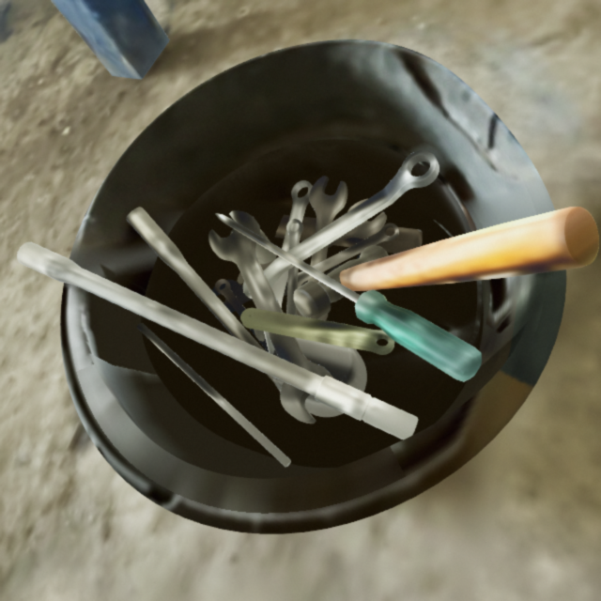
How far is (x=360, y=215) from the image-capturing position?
39.2cm

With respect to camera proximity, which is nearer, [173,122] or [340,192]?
[173,122]

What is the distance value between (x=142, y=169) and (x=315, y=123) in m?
0.150

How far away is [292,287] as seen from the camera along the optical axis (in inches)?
16.71

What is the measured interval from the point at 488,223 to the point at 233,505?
0.786 ft

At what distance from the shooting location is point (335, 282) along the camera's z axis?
369 millimetres

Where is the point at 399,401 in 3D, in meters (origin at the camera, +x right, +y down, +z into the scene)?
(0.075, 0.076, 0.380)

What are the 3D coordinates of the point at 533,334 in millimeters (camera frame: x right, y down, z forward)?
(115, 17, 248)

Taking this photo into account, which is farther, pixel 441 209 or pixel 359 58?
pixel 441 209

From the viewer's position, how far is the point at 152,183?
417 mm

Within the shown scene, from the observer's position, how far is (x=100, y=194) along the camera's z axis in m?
0.394

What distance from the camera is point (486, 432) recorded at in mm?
235

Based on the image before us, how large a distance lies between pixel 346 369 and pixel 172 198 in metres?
0.212

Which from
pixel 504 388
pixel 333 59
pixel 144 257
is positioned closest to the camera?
pixel 504 388

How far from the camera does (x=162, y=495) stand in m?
0.278

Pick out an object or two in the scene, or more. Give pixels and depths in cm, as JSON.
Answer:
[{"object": "long steel socket bar", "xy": [290, 374], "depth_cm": 32.1}, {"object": "orange hammer handle", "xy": [506, 243], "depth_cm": 24.7}, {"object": "green screwdriver", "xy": [424, 340], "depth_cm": 31.6}, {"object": "silver ring spanner", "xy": [403, 174], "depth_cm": 37.3}, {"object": "grey open spanner", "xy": [333, 204], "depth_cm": 43.1}]

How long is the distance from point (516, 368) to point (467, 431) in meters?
0.039

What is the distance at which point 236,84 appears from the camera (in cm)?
40.2
